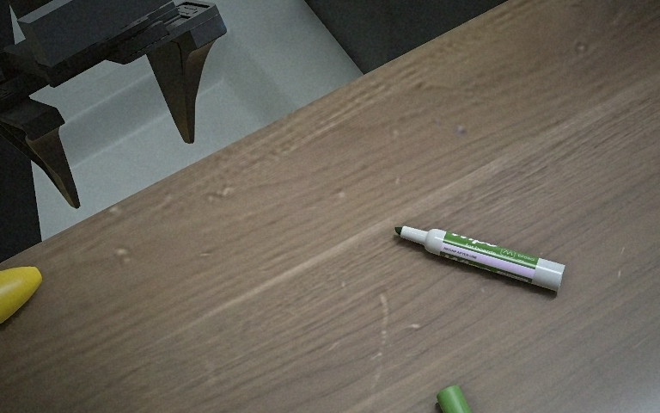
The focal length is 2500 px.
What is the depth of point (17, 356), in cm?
162.8
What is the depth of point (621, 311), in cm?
166.0
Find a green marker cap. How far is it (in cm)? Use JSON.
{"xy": [455, 399], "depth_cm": 160.7}
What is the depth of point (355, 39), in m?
2.29
